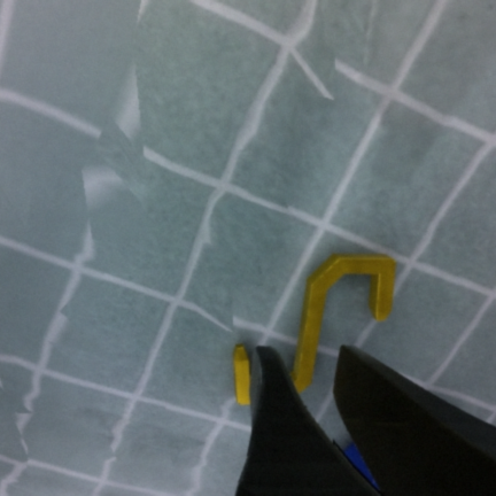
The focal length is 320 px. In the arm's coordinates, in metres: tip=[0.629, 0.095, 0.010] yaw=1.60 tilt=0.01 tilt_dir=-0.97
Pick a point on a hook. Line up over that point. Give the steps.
Hook: at (347, 262)
Where the gripper would land: (289, 342)
Offset right in the image ≈ 0.014 m
Offset up in the image ≈ 0.038 m
Image right, in the arm's axes = (cos(yaw), sin(yaw)) = (cos(1.60), sin(1.60)) = (-0.029, 1.000)
Image up, in the arm's axes = (-sin(yaw), cos(yaw)) = (-1.000, -0.029)
Move = offset right × image right + offset up × image up = 0.014 × (-0.029, 1.000) + 0.038 × (-1.000, -0.029) = (-0.038, 0.013) m
Target = tip + move = (0.629, 0.095) + (-0.038, 0.013) = (0.591, 0.108) m
Length of the move = √((-0.038)² + 0.013²) = 0.040 m
Already lined up (within 0.02 m)? 0.040 ≥ 0.02, so no
